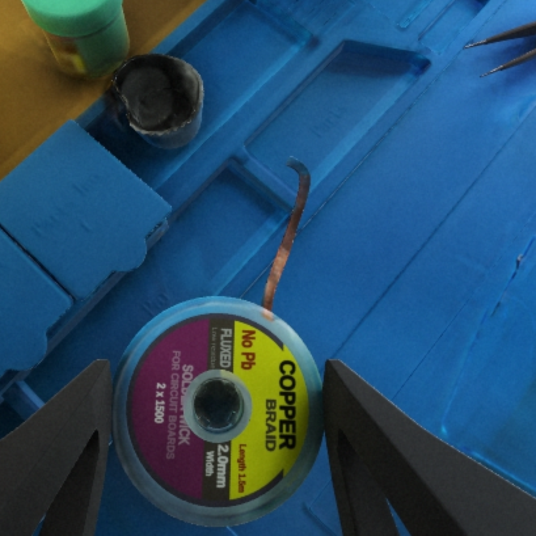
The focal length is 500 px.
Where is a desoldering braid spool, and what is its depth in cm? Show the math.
Pixel: (252, 442)
Endpoints: (125, 348), (301, 339)
Size in the image = √((301 − 125)² + (348 − 339)²) = 176 px
Real size ≈ 4.1 cm
Distance = focal length × real size / size in the image = 500 × 4.1 / 176 = 11.6 cm
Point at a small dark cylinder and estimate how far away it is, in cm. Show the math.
Pixel: (161, 118)
Endpoints: (145, 53), (183, 145)
Size in the image = √((183 − 145)² + (145 − 53)²) = 100 px
Real size ≈ 3.5 cm
Distance = focal length × real size / size in the image = 500 × 3.5 / 100 = 17.5 cm
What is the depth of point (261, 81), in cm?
19.9
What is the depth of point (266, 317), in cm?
11.9
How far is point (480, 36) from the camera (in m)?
0.21
